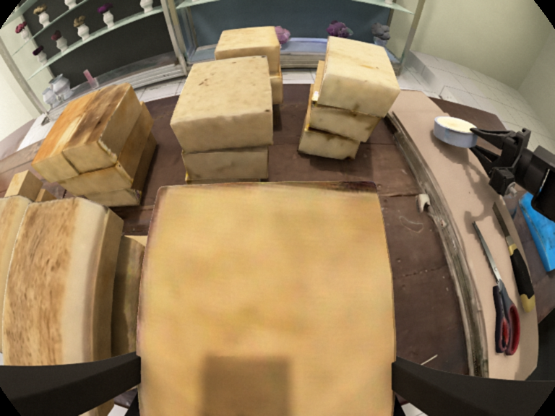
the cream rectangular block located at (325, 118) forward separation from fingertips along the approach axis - 0.232 metres
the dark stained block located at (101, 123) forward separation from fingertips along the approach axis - 0.135 metres
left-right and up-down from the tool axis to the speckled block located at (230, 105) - 0.040 metres left / 0.148 metres up
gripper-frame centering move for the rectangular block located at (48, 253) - 0.121 metres left / 0.035 metres up
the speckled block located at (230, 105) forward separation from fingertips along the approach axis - 0.132 metres
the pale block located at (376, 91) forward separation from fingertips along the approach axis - 0.166 metres
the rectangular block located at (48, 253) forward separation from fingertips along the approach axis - 0.008 metres
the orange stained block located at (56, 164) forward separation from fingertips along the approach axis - 0.130 metres
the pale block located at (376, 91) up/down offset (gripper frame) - 0.186 metres up
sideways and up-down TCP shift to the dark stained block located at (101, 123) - 0.200 metres left / 0.150 metres up
